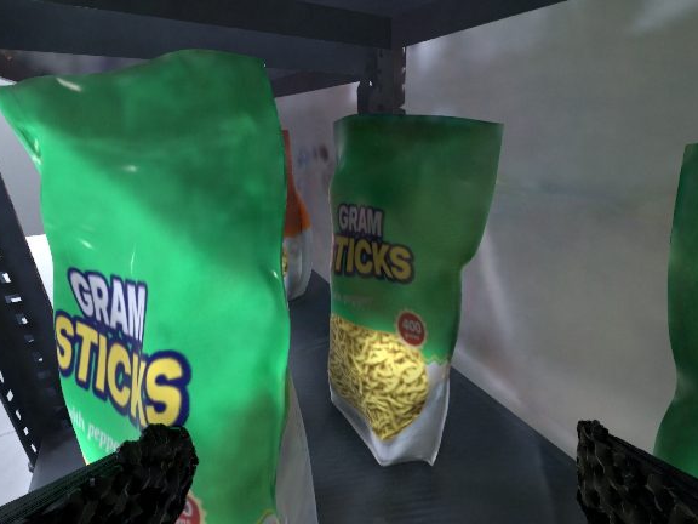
Can you estimate how far the green packet seen at <417, 254> is from pixel <86, 295>?
(A) 17.3 cm (B) 30.7 cm
A

Could you estimate how much farther pixel <342, 216> is from the camera than the green packet seen at <417, 254>?
(A) 9.8 cm (B) 5.2 cm
B

what is distance of pixel <205, 485> to the camera
(A) 4.6 cm (B) 8.1 cm (C) 14.2 cm
C

Say the depth of pixel <138, 142>.
(A) 23.4 cm (B) 41.5 cm (C) 13.2 cm (D) 73.5 cm
C

